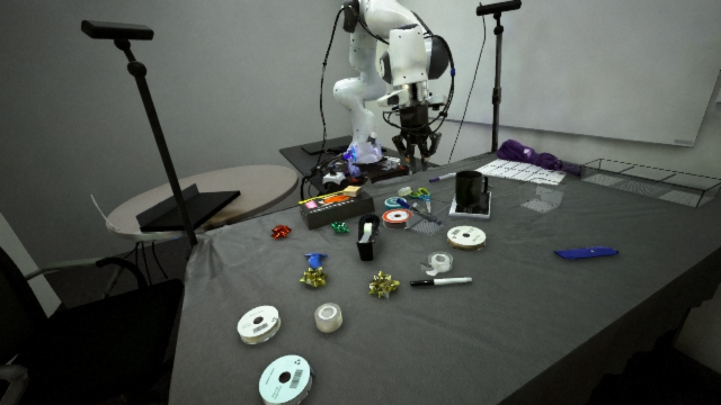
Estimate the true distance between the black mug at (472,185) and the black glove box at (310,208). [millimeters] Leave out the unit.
535
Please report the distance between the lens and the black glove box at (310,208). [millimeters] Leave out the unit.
995
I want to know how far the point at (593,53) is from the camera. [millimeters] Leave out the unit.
1103
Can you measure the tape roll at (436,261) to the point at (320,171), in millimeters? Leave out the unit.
972
